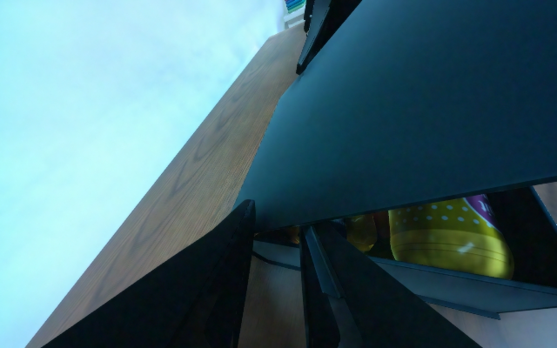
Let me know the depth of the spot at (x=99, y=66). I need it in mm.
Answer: The depth of the spot at (x=99, y=66) is 390 millimetres.
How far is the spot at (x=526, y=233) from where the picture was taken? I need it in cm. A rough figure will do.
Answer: The spot at (x=526, y=233) is at a depth of 9 centimetres.
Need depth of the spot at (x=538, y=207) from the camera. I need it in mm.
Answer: The spot at (x=538, y=207) sits 84 millimetres from the camera.
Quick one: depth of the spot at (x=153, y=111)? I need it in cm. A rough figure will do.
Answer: The distance from the camera to the spot at (x=153, y=111) is 48 centimetres.
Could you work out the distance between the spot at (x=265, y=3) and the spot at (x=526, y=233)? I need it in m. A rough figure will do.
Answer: The spot at (x=265, y=3) and the spot at (x=526, y=233) are 1.32 metres apart.
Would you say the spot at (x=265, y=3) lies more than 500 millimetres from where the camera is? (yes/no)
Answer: yes
